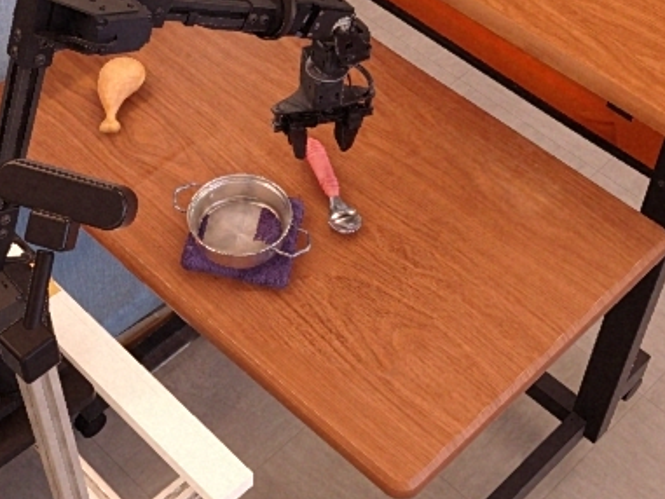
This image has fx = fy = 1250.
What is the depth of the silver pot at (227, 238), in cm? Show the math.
Real size ≈ 9.7 cm
Edges: (191, 232), (291, 209)
Size in pixels = √((291 - 191)² + (232 - 209)²) = 103 px
Depth = focal length × real size / size in pixels = 1250 × 9.7 / 103 = 117.7 cm
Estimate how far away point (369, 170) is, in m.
1.26
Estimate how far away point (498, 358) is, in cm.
112.0
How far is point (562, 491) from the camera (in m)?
1.71
